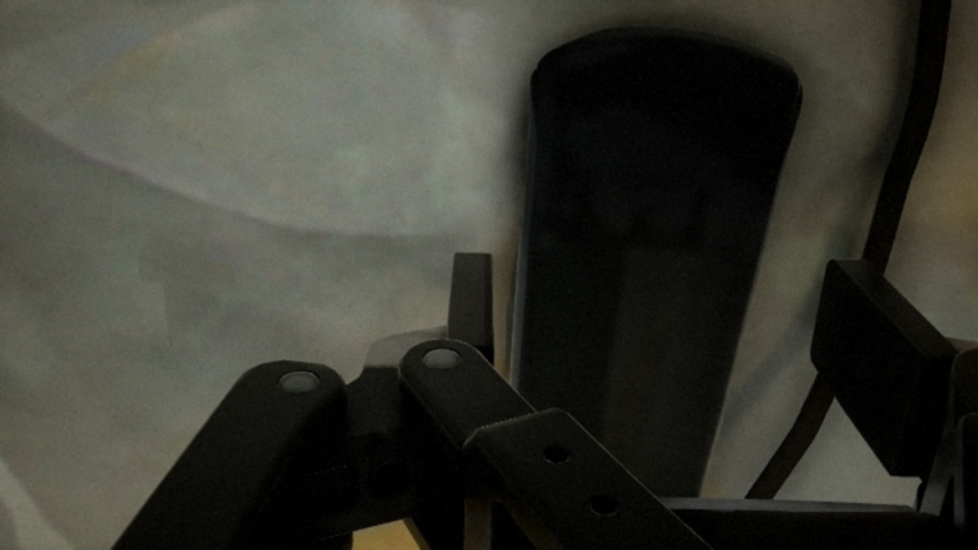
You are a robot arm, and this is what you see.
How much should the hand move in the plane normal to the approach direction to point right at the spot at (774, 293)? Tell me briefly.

Move 3.4 centimetres right and 1.3 centimetres down.

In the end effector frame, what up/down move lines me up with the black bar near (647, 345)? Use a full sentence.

In the gripper's frame, the black bar near (647, 345) sits relative to its pointing line, up or down, at 1.5 centimetres down.

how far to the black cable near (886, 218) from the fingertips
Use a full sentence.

Right now, the black cable near (886, 218) is 5.2 centimetres from the gripper tips.

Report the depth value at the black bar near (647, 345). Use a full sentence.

The black bar near (647, 345) has a depth from the camera of 18.1 centimetres.

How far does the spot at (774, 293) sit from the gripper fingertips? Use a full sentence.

The spot at (774, 293) is located 4.5 centimetres from the end effector's fingertips.

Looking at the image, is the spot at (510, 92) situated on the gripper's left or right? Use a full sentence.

In this image, the spot at (510, 92) sits on the gripper's left.

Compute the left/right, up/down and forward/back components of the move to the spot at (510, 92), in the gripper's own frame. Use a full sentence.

The gripper should go 2.7 centimetres left, 3.7 centimetres up and 0.7 centimetres forward.

